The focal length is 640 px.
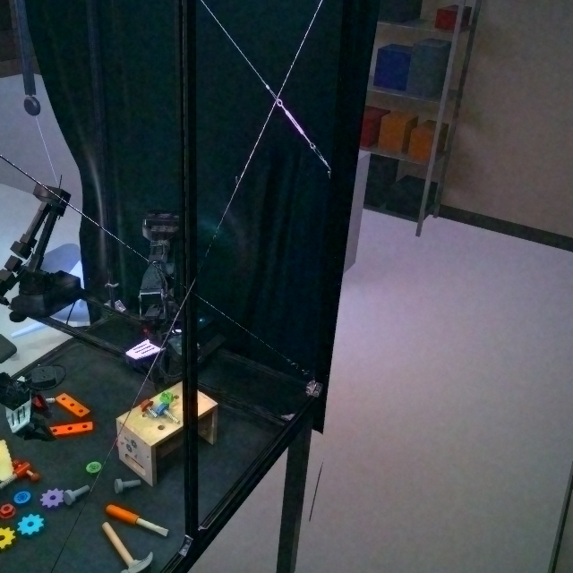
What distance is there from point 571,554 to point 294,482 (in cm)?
83.4

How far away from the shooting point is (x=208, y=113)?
1641 mm

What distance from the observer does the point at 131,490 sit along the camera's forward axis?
1.478 m

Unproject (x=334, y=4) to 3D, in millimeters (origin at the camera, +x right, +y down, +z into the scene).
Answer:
(101, -596, 1359)

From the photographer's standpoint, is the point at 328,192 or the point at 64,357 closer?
the point at 328,192

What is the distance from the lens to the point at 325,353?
1.745 metres

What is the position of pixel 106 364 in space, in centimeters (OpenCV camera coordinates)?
(-52.0, 22.7, 186.8)

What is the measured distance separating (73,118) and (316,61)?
2.823ft

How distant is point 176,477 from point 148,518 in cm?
13.0

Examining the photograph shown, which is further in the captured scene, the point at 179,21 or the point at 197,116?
the point at 197,116

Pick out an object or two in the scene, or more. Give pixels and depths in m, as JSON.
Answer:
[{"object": "hammer", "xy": [141, 568], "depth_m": 1.277}, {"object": "screwdriver", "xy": [131, 517], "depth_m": 1.390}, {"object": "clamp", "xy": [26, 466], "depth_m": 1.487}, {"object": "blue gear", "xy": [26, 523], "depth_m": 1.370}, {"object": "purple gear", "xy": [50, 495], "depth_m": 1.437}]

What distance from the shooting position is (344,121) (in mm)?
1411

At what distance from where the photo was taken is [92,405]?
5.631ft

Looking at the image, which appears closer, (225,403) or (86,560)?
(86,560)

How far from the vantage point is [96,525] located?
138.8cm

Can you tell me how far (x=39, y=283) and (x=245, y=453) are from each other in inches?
34.94

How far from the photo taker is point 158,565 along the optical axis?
4.318 feet

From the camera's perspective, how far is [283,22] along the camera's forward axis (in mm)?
1427
